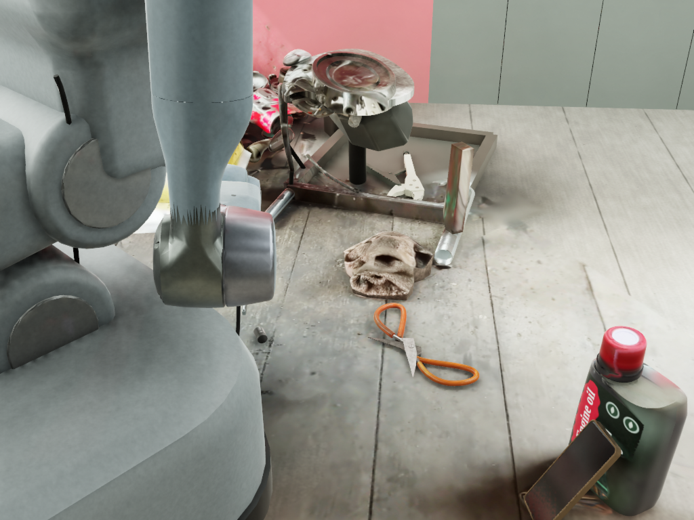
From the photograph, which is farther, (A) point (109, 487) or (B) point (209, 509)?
(B) point (209, 509)

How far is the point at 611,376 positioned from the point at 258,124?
122.6cm

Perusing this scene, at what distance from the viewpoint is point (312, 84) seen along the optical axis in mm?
1507

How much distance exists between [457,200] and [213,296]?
83.6 centimetres

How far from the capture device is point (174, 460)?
2.373ft

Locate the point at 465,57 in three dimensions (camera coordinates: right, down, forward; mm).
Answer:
(334, -570, 2168)

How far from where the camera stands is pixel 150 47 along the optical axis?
0.639 m

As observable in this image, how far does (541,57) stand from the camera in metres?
2.150

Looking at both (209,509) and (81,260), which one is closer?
(209,509)

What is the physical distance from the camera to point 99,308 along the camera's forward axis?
2.717ft

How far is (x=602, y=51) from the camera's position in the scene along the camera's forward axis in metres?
2.125

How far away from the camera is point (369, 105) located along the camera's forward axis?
142.1 centimetres

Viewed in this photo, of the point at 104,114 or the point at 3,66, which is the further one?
the point at 3,66

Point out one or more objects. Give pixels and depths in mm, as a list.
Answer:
- orange handled scissors (404, 346): 1243 mm
- brown rag (403, 264): 1393 mm
- phone (589, 459): 918 mm

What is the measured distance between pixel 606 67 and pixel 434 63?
47.6 cm

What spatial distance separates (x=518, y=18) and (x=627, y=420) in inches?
58.11

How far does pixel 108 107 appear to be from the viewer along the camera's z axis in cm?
74.1

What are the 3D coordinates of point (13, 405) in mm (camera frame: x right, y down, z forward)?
(-315, 137, 729)
